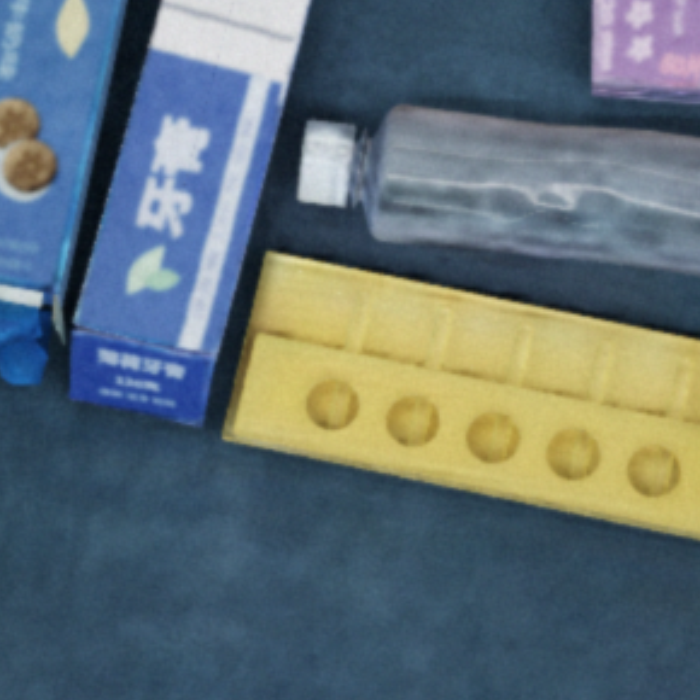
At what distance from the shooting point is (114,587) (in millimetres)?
2276

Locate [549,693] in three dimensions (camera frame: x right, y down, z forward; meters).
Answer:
(0.078, 0.135, 2.275)

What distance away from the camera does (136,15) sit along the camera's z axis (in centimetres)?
229.3

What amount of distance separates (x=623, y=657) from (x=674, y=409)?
0.330ft

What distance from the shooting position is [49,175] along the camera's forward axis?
88.02 inches

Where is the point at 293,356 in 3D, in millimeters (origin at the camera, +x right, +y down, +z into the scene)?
(-22, 2, 2259)

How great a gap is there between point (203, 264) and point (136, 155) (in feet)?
0.164

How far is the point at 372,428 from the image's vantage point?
2.257 meters

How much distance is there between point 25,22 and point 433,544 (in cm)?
26.1

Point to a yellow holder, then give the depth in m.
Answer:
(566, 426), 2.259 m

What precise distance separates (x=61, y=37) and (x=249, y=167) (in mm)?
89

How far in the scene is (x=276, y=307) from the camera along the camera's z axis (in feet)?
7.450

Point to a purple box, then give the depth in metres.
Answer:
(655, 10), 2.249 metres

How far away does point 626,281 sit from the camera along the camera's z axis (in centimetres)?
228.8

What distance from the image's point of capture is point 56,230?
7.329 ft

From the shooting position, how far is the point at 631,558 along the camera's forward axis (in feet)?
7.480
